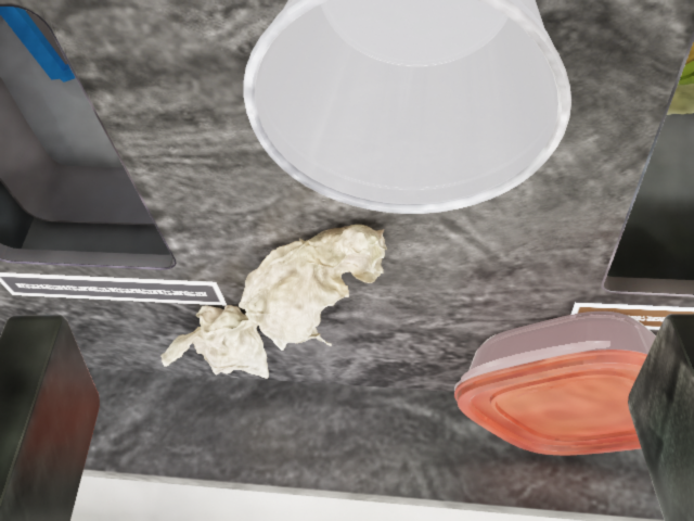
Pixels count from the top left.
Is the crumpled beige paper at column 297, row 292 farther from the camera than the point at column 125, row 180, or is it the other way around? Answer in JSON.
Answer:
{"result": "point at column 125, row 180"}
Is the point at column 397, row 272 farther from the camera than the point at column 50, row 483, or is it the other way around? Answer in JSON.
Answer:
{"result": "point at column 397, row 272"}
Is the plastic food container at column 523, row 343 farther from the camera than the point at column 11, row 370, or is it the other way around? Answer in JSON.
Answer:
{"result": "plastic food container at column 523, row 343"}
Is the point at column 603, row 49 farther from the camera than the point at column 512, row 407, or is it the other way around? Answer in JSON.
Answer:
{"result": "point at column 512, row 407"}
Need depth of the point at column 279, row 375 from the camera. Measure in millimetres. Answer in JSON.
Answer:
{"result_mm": 682}
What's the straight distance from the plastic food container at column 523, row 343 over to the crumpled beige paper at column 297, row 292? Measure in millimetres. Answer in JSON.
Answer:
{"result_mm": 173}
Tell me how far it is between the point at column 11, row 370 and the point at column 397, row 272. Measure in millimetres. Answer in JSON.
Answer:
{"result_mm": 425}
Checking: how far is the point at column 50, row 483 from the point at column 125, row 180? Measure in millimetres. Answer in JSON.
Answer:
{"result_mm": 791}
